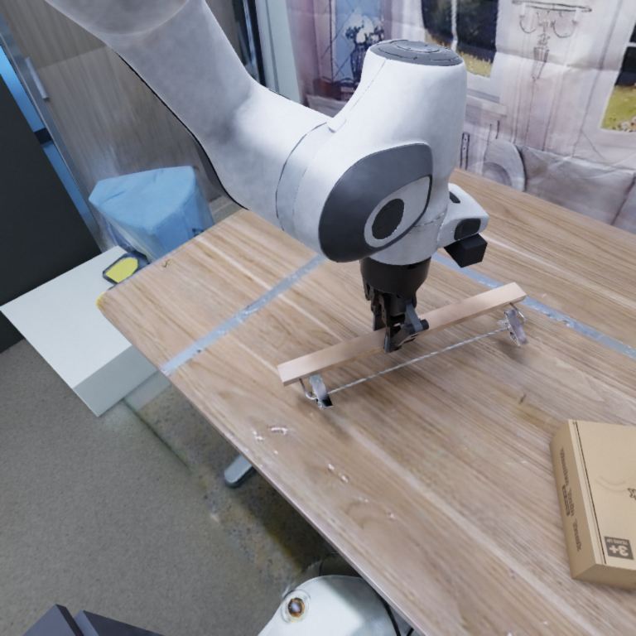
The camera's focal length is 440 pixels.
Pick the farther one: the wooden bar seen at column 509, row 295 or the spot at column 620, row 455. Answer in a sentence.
The wooden bar seen at column 509, row 295 is deeper.

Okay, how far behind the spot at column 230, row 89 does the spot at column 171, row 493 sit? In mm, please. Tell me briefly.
1075 millimeters.

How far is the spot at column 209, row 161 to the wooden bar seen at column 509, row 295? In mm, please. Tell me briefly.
approx 441 millimeters

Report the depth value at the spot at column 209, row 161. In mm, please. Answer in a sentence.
That's 358 millimeters.

